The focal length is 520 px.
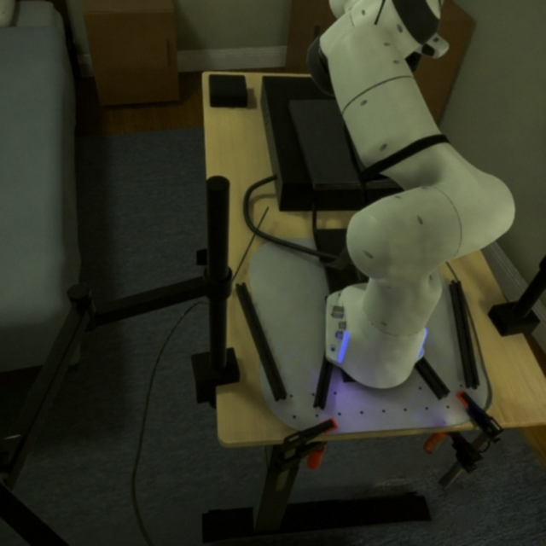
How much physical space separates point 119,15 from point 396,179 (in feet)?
7.75

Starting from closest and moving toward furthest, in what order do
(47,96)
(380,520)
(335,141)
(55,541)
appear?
(55,541)
(335,141)
(380,520)
(47,96)

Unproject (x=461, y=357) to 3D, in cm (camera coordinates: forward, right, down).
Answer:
(100.4, 36.3, 16.4)

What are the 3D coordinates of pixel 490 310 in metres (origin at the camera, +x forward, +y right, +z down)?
(1.079, 0.451, 0.079)

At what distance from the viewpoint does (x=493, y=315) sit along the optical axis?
3.519ft

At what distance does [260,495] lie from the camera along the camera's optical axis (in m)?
1.28

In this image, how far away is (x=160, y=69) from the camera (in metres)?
2.86

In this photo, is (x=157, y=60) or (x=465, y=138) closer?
(x=465, y=138)

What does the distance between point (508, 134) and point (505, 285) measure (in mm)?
637

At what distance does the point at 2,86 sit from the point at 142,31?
2.934ft

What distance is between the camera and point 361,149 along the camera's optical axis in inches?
28.59

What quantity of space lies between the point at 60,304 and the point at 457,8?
203.6 centimetres

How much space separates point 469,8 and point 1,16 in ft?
6.87

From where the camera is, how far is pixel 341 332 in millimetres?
951

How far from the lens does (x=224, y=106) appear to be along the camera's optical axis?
59.50 inches

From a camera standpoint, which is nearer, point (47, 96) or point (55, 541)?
point (55, 541)

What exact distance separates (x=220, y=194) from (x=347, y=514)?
4.072 ft

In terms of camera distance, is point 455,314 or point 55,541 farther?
point 455,314

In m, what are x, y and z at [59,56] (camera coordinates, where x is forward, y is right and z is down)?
(2.298, -0.942, -0.954)

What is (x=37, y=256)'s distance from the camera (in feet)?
4.90

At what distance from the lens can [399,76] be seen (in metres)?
0.70

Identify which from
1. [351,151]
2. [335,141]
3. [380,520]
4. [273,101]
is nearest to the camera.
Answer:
[351,151]

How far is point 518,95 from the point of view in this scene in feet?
6.73
